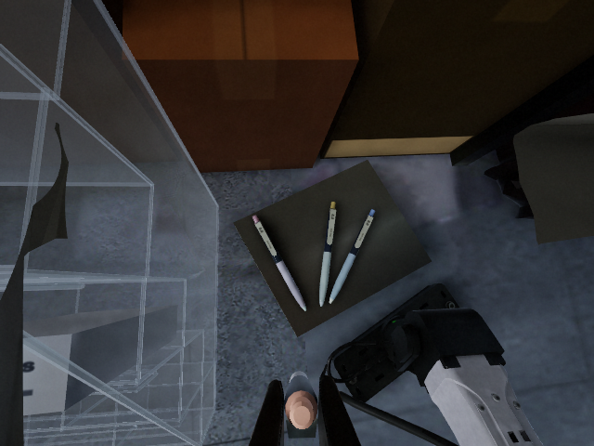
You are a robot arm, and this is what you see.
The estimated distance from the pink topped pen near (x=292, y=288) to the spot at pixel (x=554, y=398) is 440 mm.
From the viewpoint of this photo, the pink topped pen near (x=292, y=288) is 414 mm away.
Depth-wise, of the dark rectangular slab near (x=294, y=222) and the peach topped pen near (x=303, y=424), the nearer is the peach topped pen.
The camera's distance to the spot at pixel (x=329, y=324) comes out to 460 mm.
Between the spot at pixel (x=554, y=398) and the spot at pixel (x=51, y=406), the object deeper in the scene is the spot at pixel (x=554, y=398).
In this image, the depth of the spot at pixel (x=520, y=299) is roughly 499 mm.
